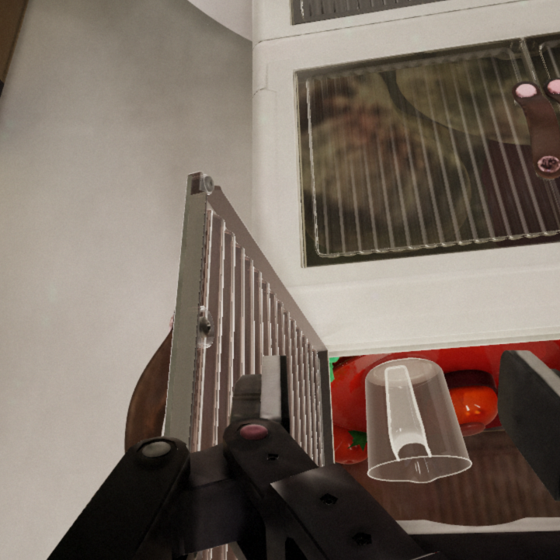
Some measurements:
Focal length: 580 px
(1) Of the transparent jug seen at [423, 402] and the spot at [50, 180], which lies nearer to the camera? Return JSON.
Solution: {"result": "transparent jug seen at [423, 402]"}
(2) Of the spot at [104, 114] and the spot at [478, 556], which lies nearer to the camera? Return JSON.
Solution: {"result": "spot at [478, 556]"}
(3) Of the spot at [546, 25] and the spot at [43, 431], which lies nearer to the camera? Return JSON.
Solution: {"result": "spot at [546, 25]"}
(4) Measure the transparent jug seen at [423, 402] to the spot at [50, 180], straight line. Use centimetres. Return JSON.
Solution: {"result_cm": 79.6}
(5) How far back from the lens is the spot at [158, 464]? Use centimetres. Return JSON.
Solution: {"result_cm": 10.4}
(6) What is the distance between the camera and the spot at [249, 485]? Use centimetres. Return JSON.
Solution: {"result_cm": 10.0}
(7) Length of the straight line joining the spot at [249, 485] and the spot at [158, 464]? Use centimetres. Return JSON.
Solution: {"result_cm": 1.7}
